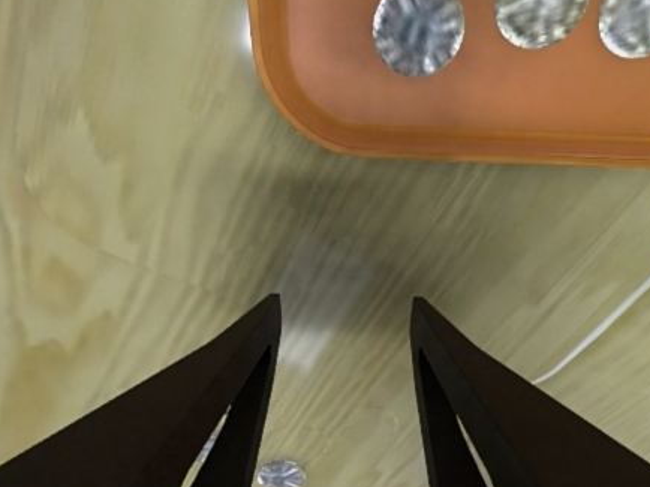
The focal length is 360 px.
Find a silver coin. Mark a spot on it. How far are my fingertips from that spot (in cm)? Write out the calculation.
Where the fingertips would meet: pixel (346, 313), depth ≈ 11.2 cm
Silver coin: pixel (276, 478), depth ≈ 19.0 cm
Forward = object depth - fingertip depth = 19.0 - 11.2 = 7.8 cm
Right of the fingertips ≈ -3.9 cm
Down from the fingertips ≈ 11.3 cm
Total distance = √(forward² + right² + down²) = √(7.8² + (-3.9)² + 11.3²) = 14.3 cm
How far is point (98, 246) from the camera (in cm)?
13.3
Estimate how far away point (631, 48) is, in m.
0.102
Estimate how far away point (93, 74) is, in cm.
10.8
